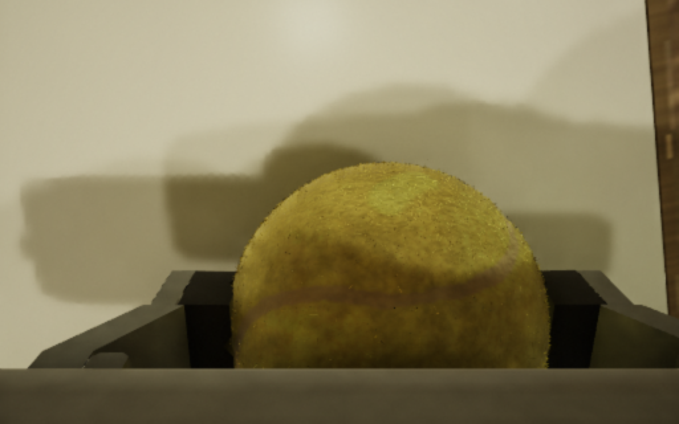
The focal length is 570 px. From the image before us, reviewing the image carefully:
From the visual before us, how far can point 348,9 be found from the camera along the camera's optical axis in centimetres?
14.4

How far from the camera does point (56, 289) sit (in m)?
0.170

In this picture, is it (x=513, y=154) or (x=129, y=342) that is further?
(x=513, y=154)

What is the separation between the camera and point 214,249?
16.6cm

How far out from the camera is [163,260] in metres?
0.167

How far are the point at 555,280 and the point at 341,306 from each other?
1.90 inches

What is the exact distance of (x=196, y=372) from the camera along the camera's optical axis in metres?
0.070

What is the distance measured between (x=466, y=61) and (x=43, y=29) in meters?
0.109

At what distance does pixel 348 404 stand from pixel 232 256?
0.109 meters

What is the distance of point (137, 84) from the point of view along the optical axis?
0.493 feet

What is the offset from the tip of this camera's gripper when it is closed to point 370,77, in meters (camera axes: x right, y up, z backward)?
(-0.001, 0.054, -0.026)

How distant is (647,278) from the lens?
0.169 meters

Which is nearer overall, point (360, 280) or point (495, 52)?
point (360, 280)

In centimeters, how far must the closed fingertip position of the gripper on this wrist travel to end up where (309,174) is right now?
4.9

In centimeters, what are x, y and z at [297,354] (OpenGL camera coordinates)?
(-0.7, -2.3, -9.0)

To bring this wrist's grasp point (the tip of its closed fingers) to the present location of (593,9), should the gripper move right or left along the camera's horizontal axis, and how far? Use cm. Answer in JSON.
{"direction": "right", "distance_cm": 5.5}

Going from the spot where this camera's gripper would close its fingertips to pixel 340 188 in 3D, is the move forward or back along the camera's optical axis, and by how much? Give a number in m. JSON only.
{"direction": "back", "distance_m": 0.021}

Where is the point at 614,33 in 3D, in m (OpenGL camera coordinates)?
(0.071, 0.046, -0.146)

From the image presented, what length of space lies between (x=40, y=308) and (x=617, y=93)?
0.176 m

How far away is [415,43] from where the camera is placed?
0.147 meters

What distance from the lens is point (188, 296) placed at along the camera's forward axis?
10.6 cm

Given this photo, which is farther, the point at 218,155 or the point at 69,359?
the point at 218,155

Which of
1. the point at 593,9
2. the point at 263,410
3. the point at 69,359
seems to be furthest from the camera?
the point at 593,9

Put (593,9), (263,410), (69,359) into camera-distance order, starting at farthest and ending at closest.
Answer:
(593,9) > (69,359) > (263,410)

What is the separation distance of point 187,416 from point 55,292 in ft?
0.422

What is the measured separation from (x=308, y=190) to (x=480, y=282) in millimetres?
36

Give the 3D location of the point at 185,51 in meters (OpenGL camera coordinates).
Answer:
(-0.040, 0.042, -0.148)
